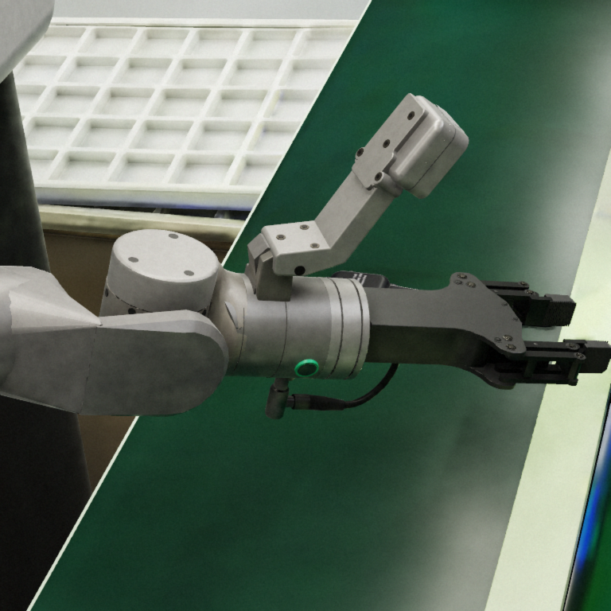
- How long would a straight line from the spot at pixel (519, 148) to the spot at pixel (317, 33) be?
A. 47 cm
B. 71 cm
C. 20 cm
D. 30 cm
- A. 47 cm
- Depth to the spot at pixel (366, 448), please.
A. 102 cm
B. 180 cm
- A. 102 cm
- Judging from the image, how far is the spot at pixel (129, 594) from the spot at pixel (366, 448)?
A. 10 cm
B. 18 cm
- B. 18 cm
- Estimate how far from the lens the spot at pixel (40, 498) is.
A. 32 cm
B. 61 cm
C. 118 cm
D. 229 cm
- C. 118 cm
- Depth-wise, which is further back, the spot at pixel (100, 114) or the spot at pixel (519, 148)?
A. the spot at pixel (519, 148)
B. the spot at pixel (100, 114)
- B. the spot at pixel (100, 114)
